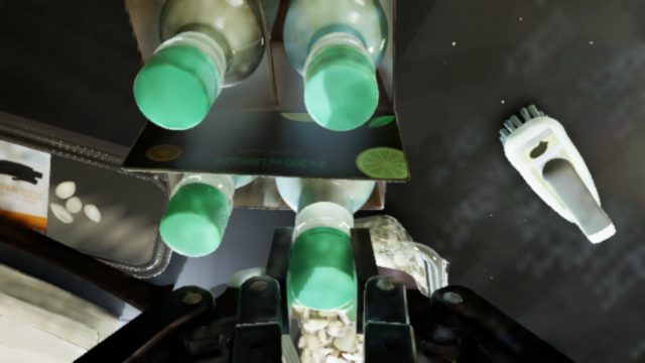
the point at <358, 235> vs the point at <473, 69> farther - The point at <473, 69>
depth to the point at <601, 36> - 30.6 cm
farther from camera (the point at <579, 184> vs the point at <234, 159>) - The point at <579, 184>
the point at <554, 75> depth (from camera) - 32.0 cm
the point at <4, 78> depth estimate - 32.1 cm
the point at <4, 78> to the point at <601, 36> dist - 41.2 cm
